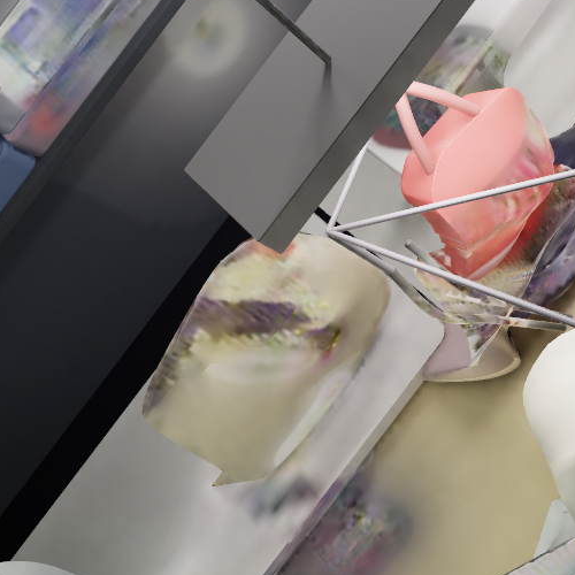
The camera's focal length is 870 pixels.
The depth at the surface at (x=565, y=521) is 58.4 inches.
Of the two, the surface at (x=439, y=93) and the beige food package located at (x=316, y=332), the farther is the beige food package located at (x=316, y=332).
Along the camera's viewing axis, the surface at (x=289, y=217) is 31.0 inches out.
Along the camera's viewing axis, the surface at (x=376, y=43) is 30.4 inches out.
distance from the beige food package located at (x=316, y=332) to the surface at (x=565, y=521) is roughly 20.9 inches
The z-distance from the camera to the surface at (x=460, y=188) is 46.3 inches.
Straight-line distance, the surface at (x=289, y=217) to the surface at (x=439, y=93): 15.8 inches.
